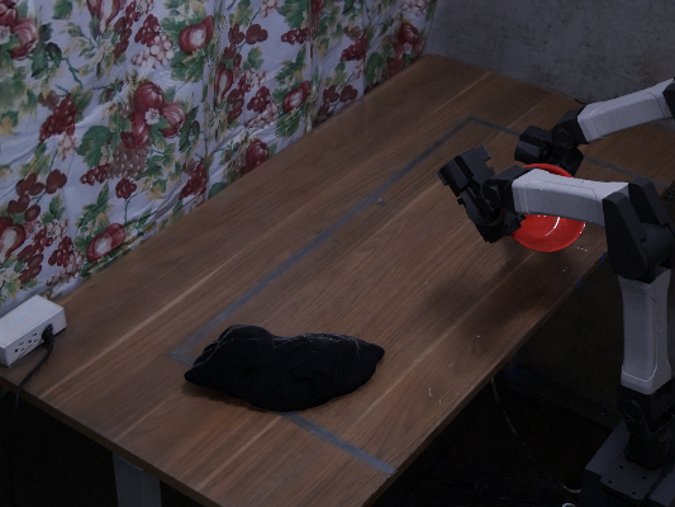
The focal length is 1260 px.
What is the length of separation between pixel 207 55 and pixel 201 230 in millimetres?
348

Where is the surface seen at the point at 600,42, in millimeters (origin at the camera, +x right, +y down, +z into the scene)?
(600, -480, 2877)

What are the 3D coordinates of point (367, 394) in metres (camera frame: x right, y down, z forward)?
(0.051, 0.238, 2.128)

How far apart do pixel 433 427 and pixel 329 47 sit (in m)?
1.08

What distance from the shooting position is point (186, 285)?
7.756 feet

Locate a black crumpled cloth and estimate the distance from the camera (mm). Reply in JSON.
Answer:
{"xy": [326, 358], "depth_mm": 2088}

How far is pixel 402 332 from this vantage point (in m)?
2.26

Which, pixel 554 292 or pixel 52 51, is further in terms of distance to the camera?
pixel 554 292

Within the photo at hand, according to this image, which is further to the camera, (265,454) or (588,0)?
(588,0)

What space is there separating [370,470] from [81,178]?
0.76 metres

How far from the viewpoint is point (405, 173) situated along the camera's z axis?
8.864 ft

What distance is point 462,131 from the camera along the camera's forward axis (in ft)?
9.35

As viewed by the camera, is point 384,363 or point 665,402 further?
point 384,363

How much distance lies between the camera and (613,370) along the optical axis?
3302mm

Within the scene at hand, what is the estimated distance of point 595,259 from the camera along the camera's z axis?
245.9 cm

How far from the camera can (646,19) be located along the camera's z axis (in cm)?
278.0

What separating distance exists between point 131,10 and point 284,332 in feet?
2.06

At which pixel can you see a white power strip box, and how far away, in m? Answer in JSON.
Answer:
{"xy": [38, 314], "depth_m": 2.211}

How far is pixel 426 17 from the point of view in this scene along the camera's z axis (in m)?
3.05
